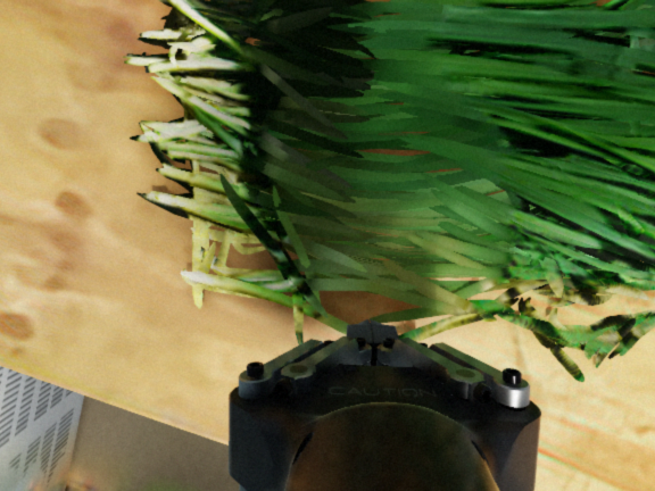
Query: Camera-to-spot at pixel <508, 127> range?
A. 98 mm
B. 138 mm
C. 195 mm
Result: C. 195 mm
Query: Between the spot at pixel <351, 393> and the spot at pixel <113, 484>, which is nearer the lens?
A. the spot at pixel <351, 393>
B. the spot at pixel <113, 484>
Result: A. the spot at pixel <351, 393>
Query: Is the camera closer to the spot at pixel <420, 482> than to the spot at pixel <578, 325>?
A. Yes
B. No
Result: A. Yes
